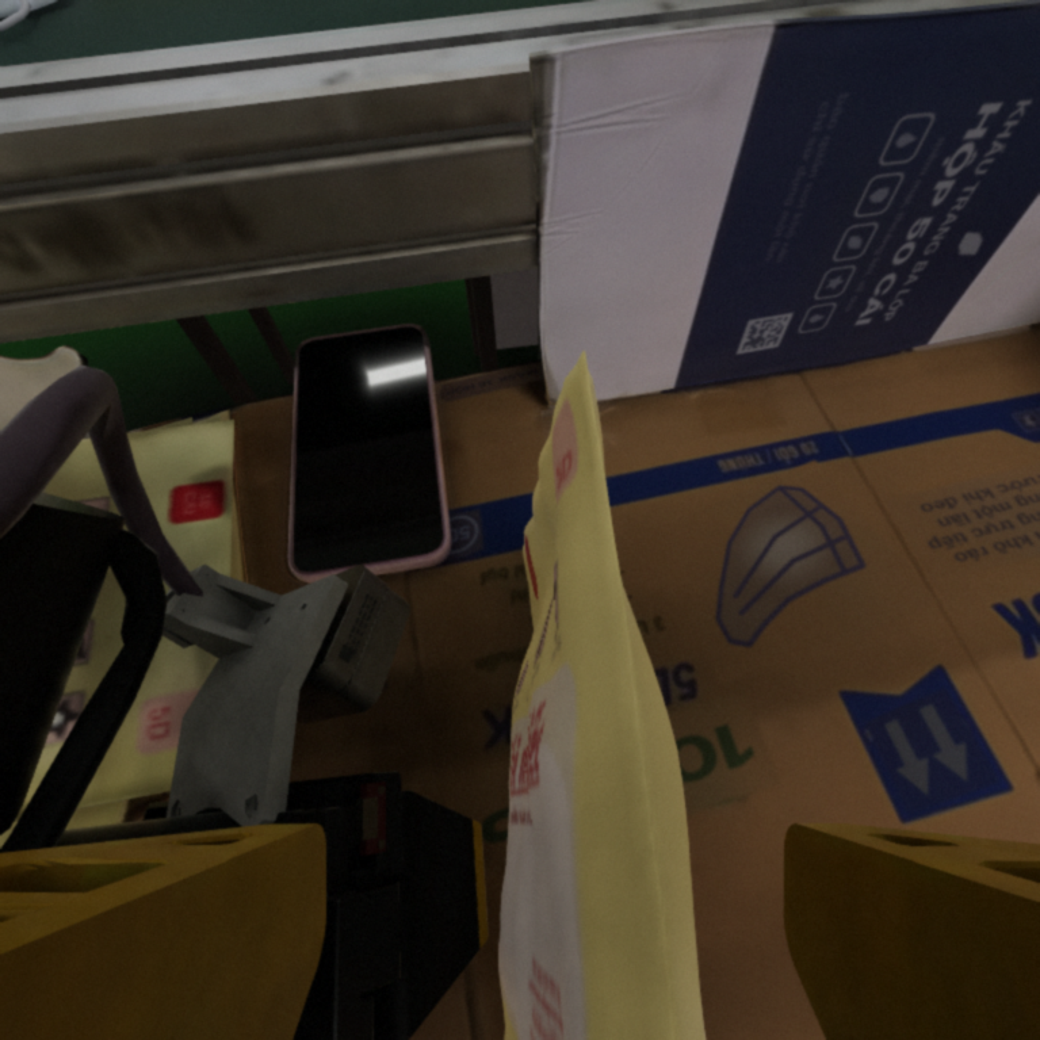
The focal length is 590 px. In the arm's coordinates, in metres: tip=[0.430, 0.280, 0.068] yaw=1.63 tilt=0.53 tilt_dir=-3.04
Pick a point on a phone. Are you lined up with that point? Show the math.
Phone: at (344, 401)
Spot straight below the gripper: (544, 855)
Error right in the image: about -0.106 m
Error up in the image: about 0.219 m
Image right, in the arm's axes = (cos(yaw), sin(yaw)) = (cos(1.63), sin(1.63)) = (-0.059, 0.998)
Image up, in the arm's axes = (-sin(yaw), cos(yaw)) = (-0.998, -0.059)
Move = error right * image right + error up * image up = -0.106 * (-0.059, 0.998) + 0.219 * (-0.998, -0.059) = (-0.212, -0.119) m
Goal = tip + move = (0.430, 0.280) + (-0.212, -0.119) = (0.218, 0.161) m
Distance to move = sqrt((-0.212)^2 + (-0.119)^2) = 0.243 m
Lined up (within 0.02 m)? 0.243 >= 0.02, so no
